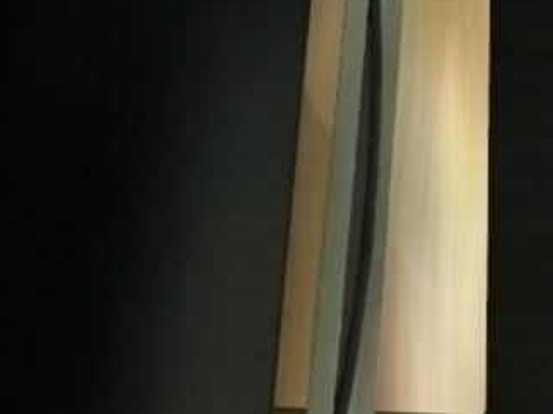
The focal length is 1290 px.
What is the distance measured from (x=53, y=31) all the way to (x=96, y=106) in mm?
64

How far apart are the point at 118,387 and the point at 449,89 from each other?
0.959ft

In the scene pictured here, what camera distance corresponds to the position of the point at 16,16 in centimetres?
86.0

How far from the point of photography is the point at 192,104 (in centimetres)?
82.8

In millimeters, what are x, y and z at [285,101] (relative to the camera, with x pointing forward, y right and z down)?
(829, 6, -68)

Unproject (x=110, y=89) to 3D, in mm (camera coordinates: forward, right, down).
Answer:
(834, -104, -75)

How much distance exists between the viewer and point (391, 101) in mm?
805

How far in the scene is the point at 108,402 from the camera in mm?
742

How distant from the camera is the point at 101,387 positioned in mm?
746

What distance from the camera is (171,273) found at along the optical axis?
777mm

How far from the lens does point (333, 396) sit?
722 mm

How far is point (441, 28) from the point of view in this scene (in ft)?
2.87

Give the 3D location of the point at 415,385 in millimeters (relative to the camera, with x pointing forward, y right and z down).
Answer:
(762, 83, 106)

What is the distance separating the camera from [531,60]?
1.73 meters
